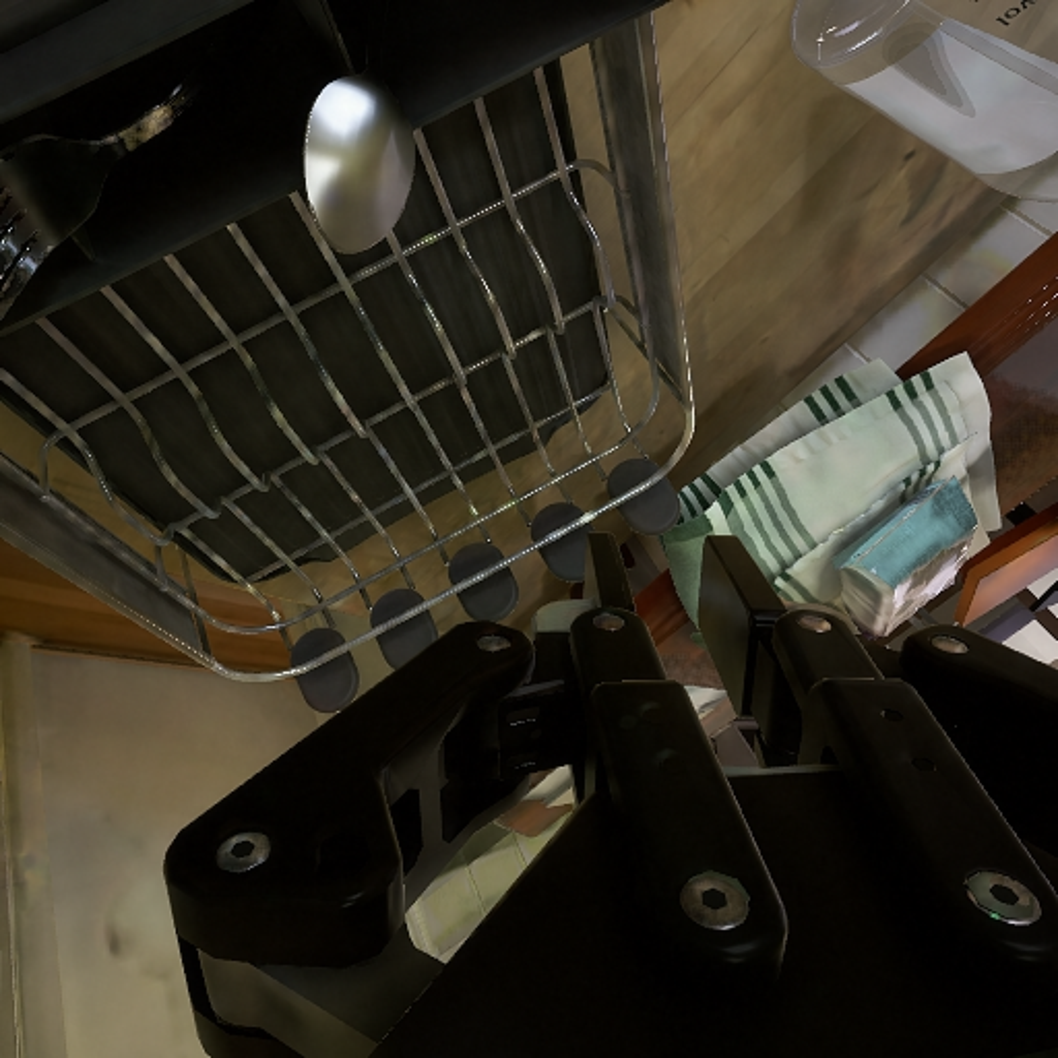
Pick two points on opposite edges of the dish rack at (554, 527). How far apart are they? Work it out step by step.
True size ≈ 34.1 cm
Edges: (64, 577), (679, 267)
Size in the image = √((679 − 64)² + (577 − 267)²) = 689 px
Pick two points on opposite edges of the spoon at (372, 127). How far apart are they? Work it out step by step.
True size ≈ 3.2 cm
Edges: (305, 127), (411, 127)
Size in the image = 411 − 305 = 106 px
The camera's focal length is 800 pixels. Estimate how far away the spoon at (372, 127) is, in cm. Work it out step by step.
Depth = focal length × true size ÷ size in the image = 800 × 3.2 ÷ 106 = 24.2 cm
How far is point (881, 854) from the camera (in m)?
0.08
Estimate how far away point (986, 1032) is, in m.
0.07
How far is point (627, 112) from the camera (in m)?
0.35
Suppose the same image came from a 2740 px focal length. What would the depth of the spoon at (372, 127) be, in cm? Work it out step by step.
Depth = focal length × true size ÷ size in the image = 2740 × 3.2 ÷ 106 = 82.7 cm
